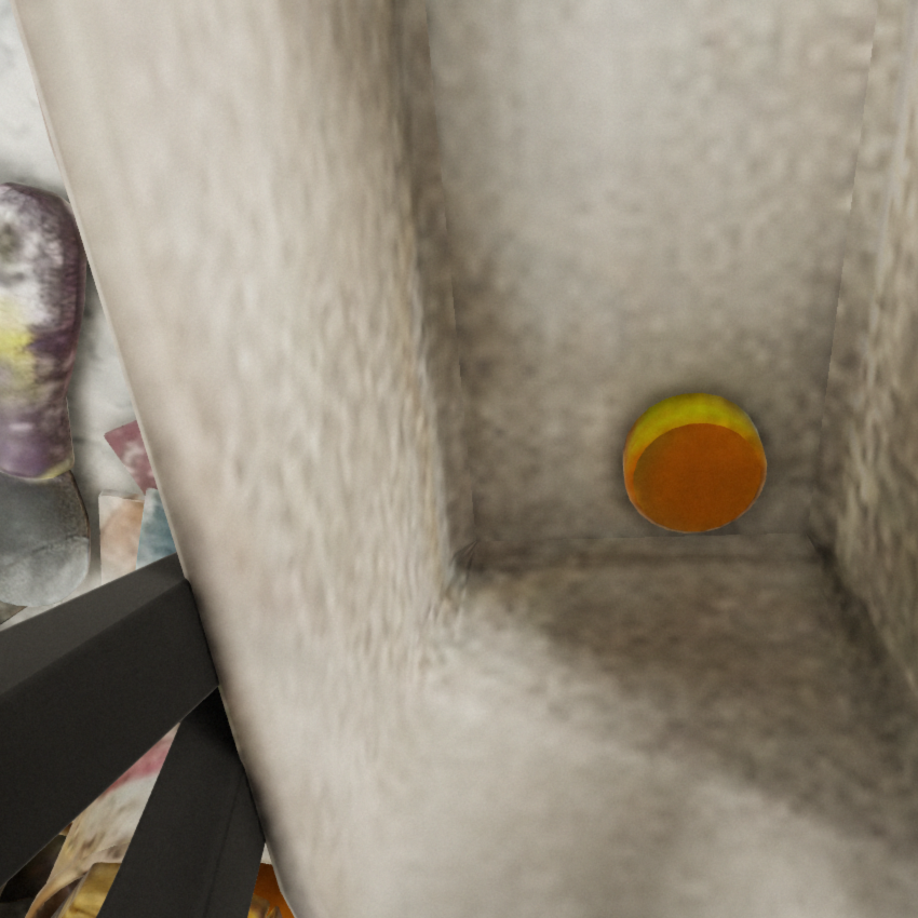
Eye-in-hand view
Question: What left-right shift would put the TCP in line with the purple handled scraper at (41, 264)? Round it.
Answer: 18cm left

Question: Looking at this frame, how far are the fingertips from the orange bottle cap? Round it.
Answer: About 3cm

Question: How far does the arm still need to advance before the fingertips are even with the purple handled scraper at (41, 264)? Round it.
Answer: About 23cm

